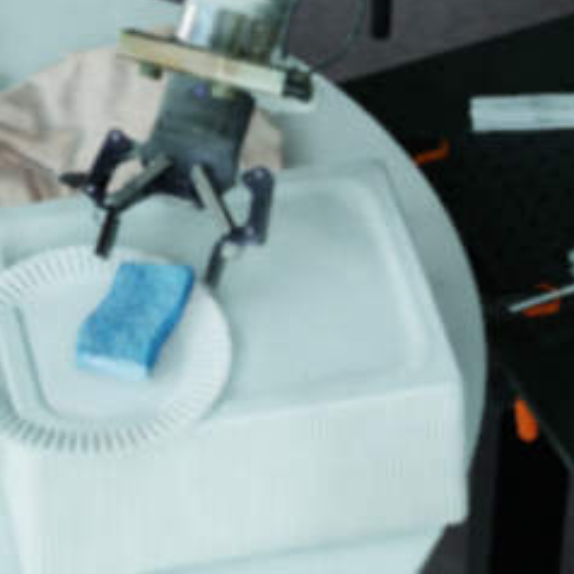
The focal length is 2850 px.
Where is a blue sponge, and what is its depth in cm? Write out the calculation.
Location: (109, 334)
Endpoints: (104, 301), (168, 335)
Apparent span = √((168 - 104)² + (335 - 301)²) = 72 px
Physical span ≈ 5.9 cm
Distance = focal length × physical span / apparent span = 2850 × 5.9 / 72 = 233.5 cm
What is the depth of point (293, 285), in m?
2.318
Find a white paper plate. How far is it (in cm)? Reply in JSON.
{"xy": [201, 338], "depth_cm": 226.9}
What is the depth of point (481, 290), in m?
2.691
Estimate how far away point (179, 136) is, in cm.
231.3
